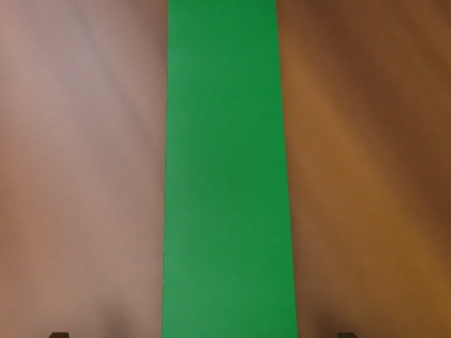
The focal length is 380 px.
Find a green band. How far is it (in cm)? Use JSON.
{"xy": [215, 265], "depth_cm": 14.7}
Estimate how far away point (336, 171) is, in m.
0.160
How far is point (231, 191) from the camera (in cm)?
15.4
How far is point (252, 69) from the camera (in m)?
0.169
